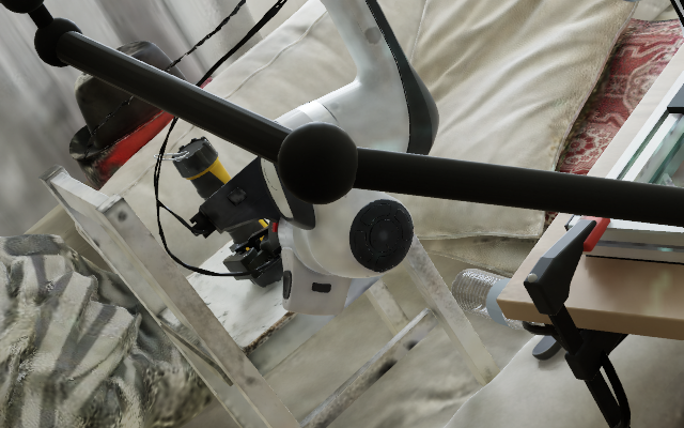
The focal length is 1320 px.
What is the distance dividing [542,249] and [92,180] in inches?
36.91

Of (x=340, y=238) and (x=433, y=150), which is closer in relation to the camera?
(x=340, y=238)

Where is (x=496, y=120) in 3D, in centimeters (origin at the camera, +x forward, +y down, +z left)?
(189.7, -13.5, -22.3)

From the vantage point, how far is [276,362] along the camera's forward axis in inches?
62.72

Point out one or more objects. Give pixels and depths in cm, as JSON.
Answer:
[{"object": "white chair", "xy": [219, 341], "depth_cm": 153.9}]

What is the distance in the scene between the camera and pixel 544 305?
1166mm

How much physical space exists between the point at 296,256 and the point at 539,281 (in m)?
0.299

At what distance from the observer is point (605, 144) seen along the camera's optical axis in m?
1.861

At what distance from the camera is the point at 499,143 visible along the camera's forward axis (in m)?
1.868

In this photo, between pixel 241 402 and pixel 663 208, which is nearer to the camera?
pixel 663 208

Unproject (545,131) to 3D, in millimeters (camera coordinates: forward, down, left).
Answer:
(1865, -117, -289)

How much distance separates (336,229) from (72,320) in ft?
2.238

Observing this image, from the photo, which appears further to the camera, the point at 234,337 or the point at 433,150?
the point at 433,150

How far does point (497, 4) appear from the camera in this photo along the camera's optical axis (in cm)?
201.8

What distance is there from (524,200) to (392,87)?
18.44 inches

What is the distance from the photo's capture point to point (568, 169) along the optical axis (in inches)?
73.27

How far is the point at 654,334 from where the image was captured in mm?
1160

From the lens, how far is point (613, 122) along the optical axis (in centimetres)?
189.9
